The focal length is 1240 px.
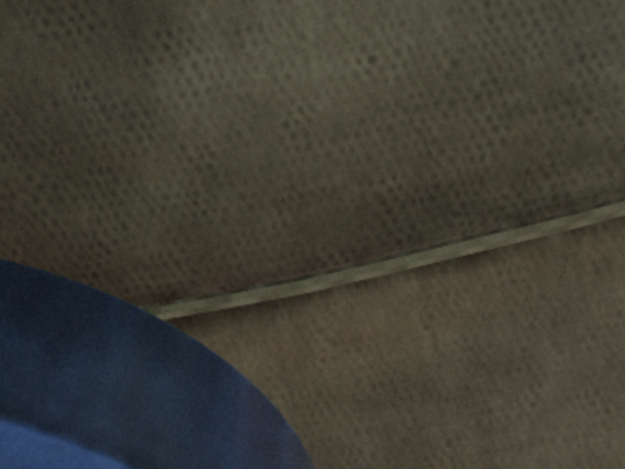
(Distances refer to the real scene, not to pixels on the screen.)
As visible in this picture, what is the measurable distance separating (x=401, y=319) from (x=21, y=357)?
0.23 meters

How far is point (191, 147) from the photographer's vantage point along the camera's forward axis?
0.31 m

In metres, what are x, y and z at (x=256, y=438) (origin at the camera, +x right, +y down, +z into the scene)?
(-0.007, 0.025, 0.151)

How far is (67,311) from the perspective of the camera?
0.14 metres

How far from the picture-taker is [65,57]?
295 millimetres

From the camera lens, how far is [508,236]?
32.0 cm

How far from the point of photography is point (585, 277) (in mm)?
359

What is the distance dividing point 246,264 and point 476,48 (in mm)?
79

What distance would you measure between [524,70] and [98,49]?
10.2 cm

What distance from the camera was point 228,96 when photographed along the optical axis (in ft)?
0.99

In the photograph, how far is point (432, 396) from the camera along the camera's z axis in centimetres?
36.2

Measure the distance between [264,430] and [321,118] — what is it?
0.524 ft

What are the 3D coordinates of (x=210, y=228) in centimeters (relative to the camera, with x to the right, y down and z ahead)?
(-2.6, -0.1, 31.5)

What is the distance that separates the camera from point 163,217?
31.3 cm

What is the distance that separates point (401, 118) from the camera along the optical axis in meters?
0.30

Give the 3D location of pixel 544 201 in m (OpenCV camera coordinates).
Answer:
(0.058, -0.008, 0.317)

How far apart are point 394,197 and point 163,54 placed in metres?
0.07

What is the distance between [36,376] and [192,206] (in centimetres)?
18.2
